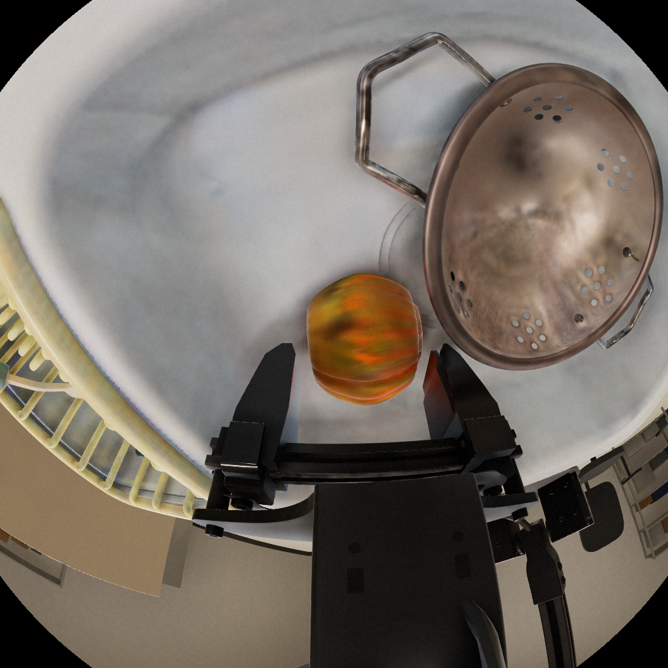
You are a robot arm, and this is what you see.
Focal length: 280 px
Question: How much farther forward along the gripper's axis is the spot at pixel x=304, y=66 than the fingertips? No need to be exact.
Answer: 0.02m

Question: the metal colander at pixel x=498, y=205 less than 0.04m from the end effector fingertips
True or false?
Answer: False

Question: Can you see if the spot at pixel x=304, y=66 is left of the fingertips? True or false?
Answer: True

Question: The gripper tips — how far from the spot at pixel x=432, y=348? No need to be exact.
Answer: 0.04m

Question: How far past the fingertips, in the pointing direction, is the spot at pixel x=345, y=162? No need to be exact.
Answer: 0.02m

